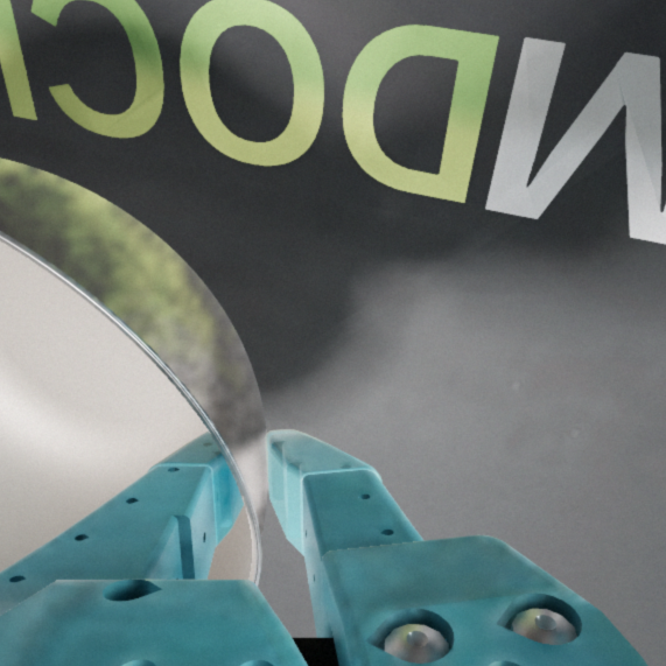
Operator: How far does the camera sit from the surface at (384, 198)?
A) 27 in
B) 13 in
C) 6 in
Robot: C)
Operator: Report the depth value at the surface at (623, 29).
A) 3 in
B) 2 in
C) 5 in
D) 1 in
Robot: C)
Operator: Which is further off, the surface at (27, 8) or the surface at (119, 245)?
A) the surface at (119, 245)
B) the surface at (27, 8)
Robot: B)
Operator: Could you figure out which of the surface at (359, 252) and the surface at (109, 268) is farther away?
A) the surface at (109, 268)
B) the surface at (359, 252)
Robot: B)
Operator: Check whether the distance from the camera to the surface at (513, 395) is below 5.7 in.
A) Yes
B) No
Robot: B)
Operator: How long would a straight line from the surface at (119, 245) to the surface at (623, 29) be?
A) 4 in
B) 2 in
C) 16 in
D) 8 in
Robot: A)
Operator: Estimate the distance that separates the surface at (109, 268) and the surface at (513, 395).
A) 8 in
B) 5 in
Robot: B)
